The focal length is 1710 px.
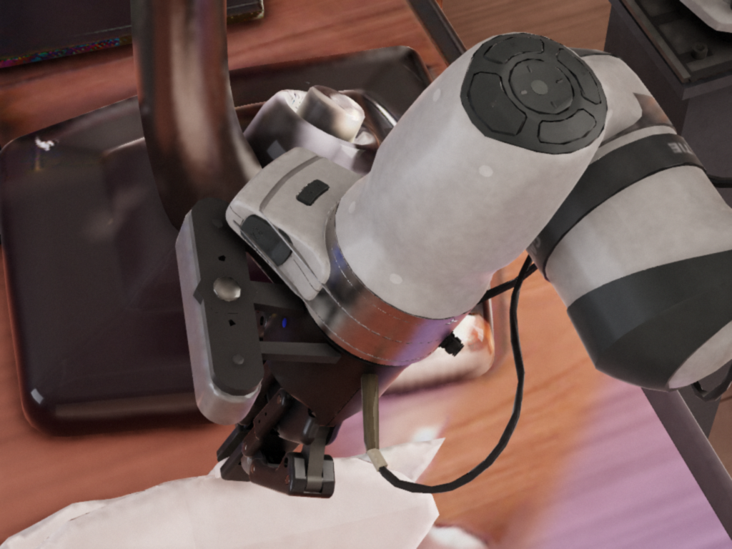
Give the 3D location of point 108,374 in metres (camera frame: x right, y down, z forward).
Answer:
(-0.172, 0.067, 1.141)

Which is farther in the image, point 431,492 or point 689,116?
point 689,116

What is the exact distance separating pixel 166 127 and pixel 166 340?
165mm

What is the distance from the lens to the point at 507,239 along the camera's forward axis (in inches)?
31.62

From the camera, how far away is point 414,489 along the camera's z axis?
2.846 ft

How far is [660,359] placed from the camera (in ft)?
2.711

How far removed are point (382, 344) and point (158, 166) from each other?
305 mm

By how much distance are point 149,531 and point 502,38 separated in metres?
0.407

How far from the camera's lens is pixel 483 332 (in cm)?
117.4

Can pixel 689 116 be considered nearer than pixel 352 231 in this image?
No

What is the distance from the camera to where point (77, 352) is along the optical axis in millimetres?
1147

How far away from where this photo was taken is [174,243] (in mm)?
1169

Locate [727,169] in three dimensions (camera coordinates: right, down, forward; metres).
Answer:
(0.315, -0.092, 1.490)

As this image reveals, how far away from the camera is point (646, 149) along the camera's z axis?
2.758 ft

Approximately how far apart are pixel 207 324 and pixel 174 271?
1.009 ft

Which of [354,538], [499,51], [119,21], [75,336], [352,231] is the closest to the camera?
[499,51]

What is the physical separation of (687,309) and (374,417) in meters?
0.175

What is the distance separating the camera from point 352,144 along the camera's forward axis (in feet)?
3.886

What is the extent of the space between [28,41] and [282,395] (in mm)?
533

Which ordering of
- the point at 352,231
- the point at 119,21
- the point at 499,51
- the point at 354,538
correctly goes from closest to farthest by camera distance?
the point at 499,51, the point at 352,231, the point at 354,538, the point at 119,21

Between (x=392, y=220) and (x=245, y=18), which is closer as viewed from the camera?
(x=392, y=220)

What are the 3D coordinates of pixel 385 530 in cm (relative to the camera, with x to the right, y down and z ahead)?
(1.2, 16.0, 106.6)

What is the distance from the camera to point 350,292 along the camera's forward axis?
2.788 feet
